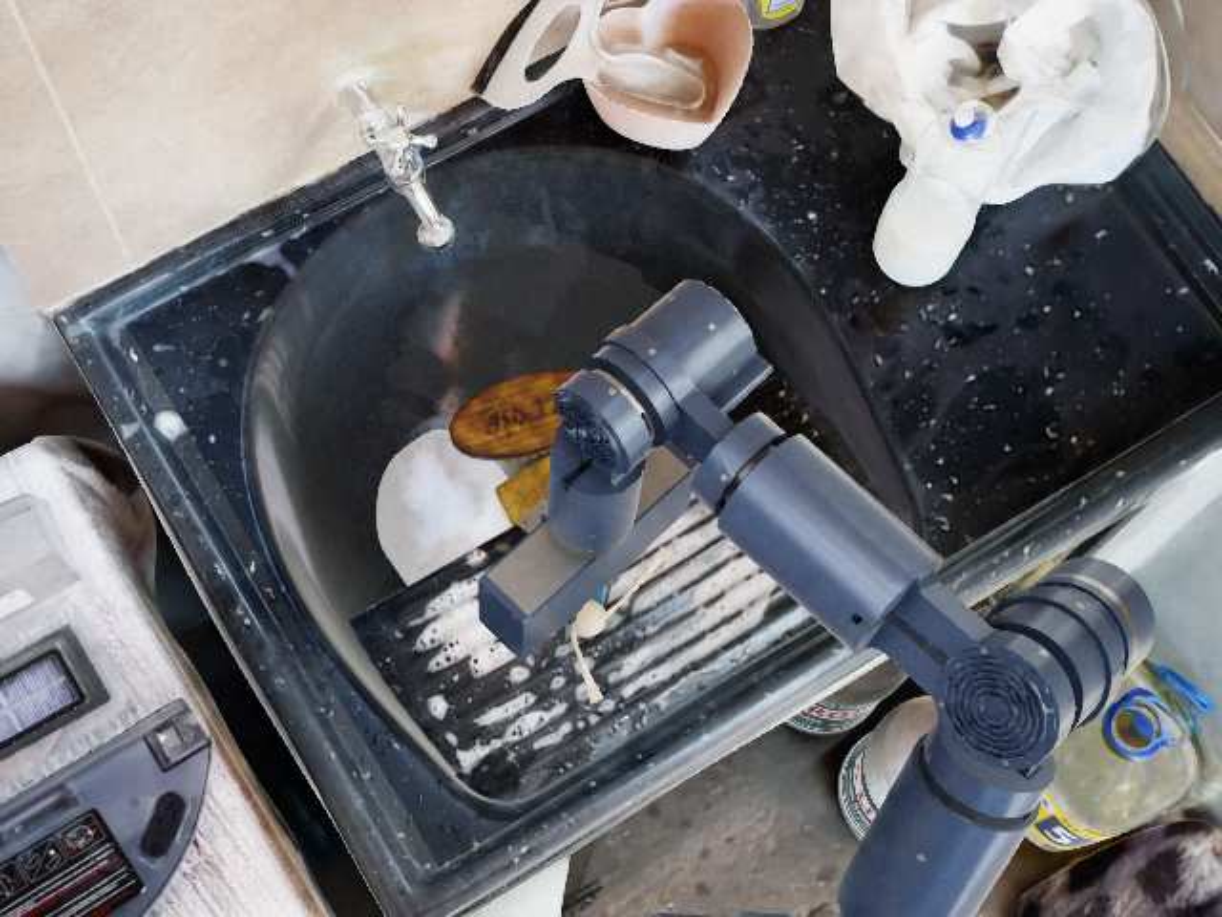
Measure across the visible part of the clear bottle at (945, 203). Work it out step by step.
Physical span ≈ 5.8 cm
Opposite edges: (901, 181), (975, 218)
Span in the image = √((975 - 901)² + (218 - 181)²) = 83 px
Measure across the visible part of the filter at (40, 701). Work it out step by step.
Physical span ≈ 6.4 cm
Opposite edges: (13, 652), (57, 731)
Span in the image = √((57 - 13)² + (731 - 652)²) = 90 px
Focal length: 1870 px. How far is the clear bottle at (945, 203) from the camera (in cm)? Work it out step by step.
Depth = focal length × physical span / span in the image = 1870 × 5.8 / 83 = 130.7 cm
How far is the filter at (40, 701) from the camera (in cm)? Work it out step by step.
Depth = focal length × physical span / span in the image = 1870 × 6.4 / 90 = 133.0 cm
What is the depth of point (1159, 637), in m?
2.007
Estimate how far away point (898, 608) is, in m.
1.024
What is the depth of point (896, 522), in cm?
103.0
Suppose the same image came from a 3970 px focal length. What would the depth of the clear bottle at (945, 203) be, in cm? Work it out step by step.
Depth = focal length × physical span / span in the image = 3970 × 5.8 / 83 = 277.4 cm
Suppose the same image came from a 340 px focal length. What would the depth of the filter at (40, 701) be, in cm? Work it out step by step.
Depth = focal length × physical span / span in the image = 340 × 6.4 / 90 = 24.2 cm
